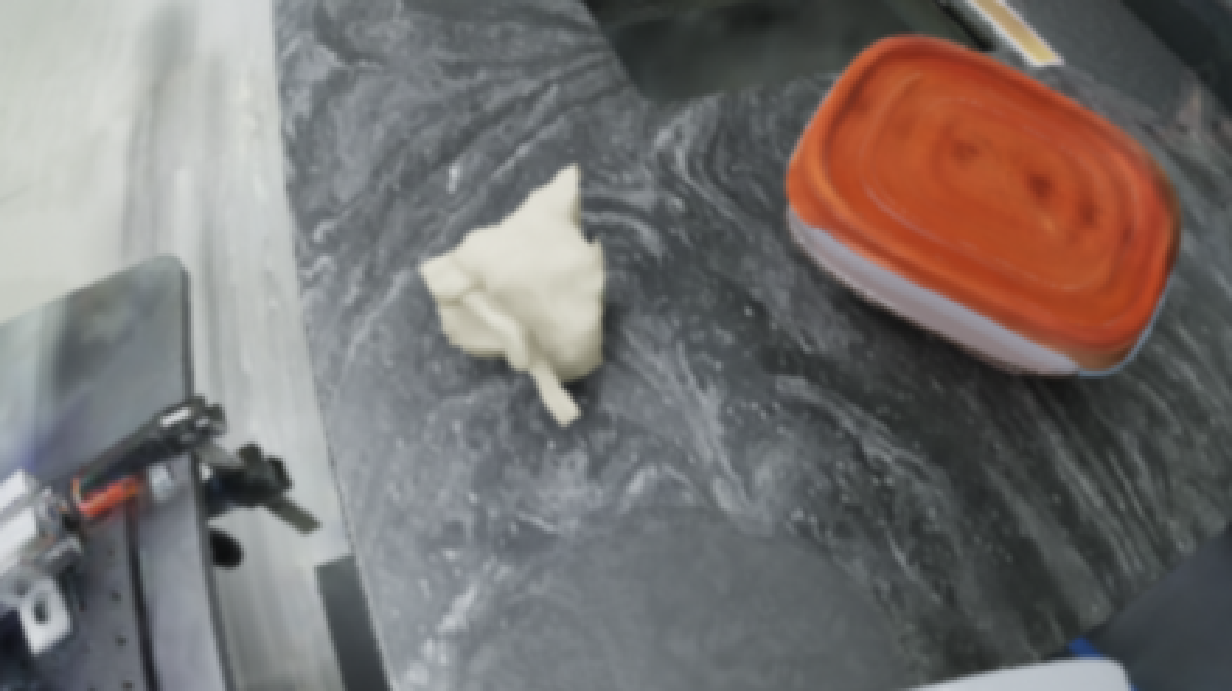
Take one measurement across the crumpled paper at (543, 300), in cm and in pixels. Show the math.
Actual size ≈ 6.6 cm
Edges: (493, 225), (590, 370)
Size in the image = √((590 - 493)² + (370 - 225)²) = 174 px
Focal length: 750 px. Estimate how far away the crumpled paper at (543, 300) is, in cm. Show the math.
Depth = focal length × actual size / size in the image = 750 × 6.6 / 174 = 28.4 cm
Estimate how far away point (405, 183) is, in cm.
32.3
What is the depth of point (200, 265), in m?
1.36
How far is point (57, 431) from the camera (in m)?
0.39
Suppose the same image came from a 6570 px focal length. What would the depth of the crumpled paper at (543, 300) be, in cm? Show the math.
Depth = focal length × actual size / size in the image = 6570 × 6.6 / 174 = 249.2 cm
